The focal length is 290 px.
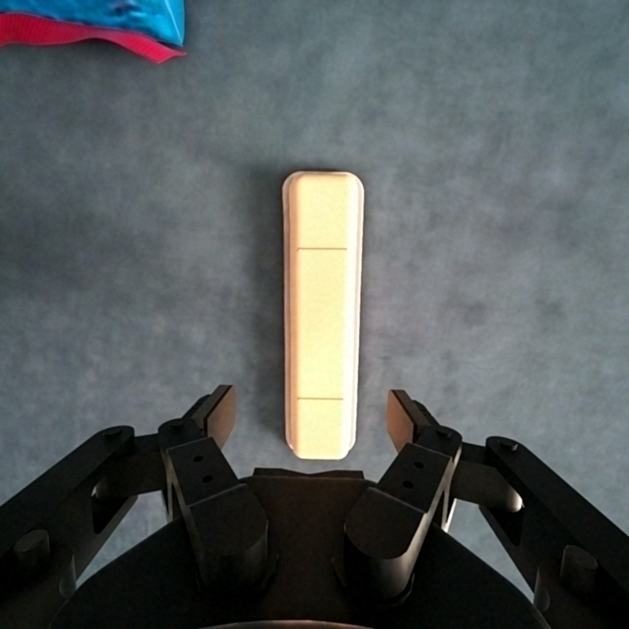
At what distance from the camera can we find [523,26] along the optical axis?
18.2cm

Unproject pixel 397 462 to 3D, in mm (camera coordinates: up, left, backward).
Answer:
(-39, -22, -77)

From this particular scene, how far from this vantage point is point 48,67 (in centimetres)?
19.1

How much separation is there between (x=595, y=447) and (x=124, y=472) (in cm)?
30.7

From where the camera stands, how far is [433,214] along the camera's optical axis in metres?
0.200

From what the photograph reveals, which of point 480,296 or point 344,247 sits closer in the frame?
point 344,247

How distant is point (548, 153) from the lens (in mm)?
192

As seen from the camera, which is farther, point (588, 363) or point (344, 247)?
point (588, 363)

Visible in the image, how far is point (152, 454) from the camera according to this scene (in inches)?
3.73

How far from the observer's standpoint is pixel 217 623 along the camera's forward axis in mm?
46

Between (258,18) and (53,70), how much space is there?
13.9 cm

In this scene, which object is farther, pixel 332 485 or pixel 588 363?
pixel 588 363

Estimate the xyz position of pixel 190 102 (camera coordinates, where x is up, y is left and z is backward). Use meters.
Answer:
(0.139, 0.082, -0.193)

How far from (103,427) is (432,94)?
0.336m

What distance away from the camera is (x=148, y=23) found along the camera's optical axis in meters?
0.173

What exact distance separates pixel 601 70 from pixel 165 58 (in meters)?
0.265

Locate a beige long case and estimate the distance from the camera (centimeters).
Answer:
(322, 406), 19.8 centimeters

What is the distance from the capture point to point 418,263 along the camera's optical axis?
205 mm
